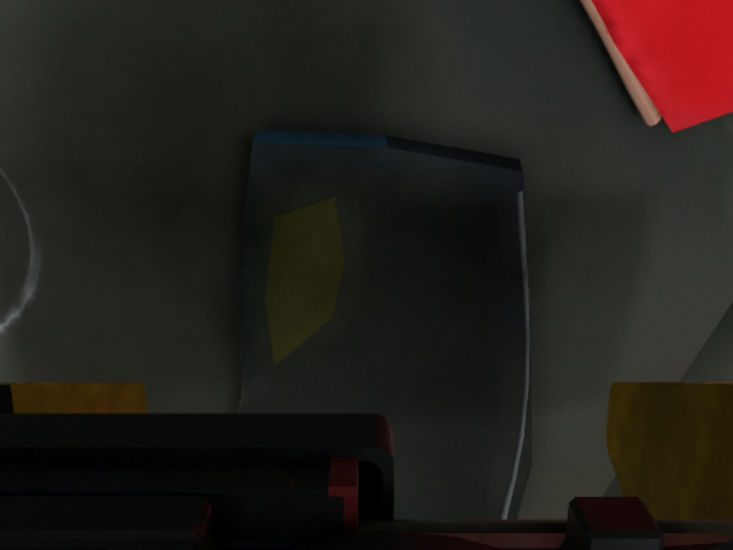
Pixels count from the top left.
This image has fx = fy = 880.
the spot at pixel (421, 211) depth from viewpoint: 0.200 m.
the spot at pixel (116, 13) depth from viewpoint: 0.181 m.
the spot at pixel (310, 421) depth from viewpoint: 0.093 m.
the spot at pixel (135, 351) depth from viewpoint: 0.232 m.
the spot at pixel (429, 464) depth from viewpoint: 0.247 m.
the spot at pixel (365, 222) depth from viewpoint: 0.202 m.
